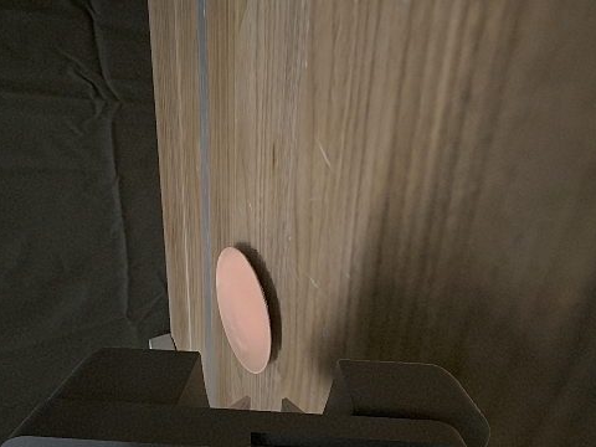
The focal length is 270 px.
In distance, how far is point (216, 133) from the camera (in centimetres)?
24.4

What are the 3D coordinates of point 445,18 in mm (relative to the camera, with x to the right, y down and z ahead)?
(43, -62, 89)

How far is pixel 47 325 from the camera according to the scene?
43.0 cm

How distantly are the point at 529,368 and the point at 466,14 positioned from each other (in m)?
0.10

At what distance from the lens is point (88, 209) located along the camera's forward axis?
429mm

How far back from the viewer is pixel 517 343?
8.4 cm

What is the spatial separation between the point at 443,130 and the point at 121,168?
1.652ft

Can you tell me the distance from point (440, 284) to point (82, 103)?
0.52 metres

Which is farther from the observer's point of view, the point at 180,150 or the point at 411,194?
the point at 180,150

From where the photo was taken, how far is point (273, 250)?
186 millimetres

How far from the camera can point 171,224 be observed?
45.2 cm

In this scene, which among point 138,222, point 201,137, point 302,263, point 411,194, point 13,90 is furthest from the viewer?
point 138,222

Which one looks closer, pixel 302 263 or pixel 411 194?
pixel 411 194

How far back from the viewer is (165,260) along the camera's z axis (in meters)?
0.55

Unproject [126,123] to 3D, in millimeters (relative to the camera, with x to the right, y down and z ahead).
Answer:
(-293, -168, 434)

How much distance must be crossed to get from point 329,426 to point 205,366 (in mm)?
403

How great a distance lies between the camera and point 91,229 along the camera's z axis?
1.436 feet

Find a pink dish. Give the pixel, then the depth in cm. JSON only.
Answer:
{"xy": [231, 272], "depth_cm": 24.0}
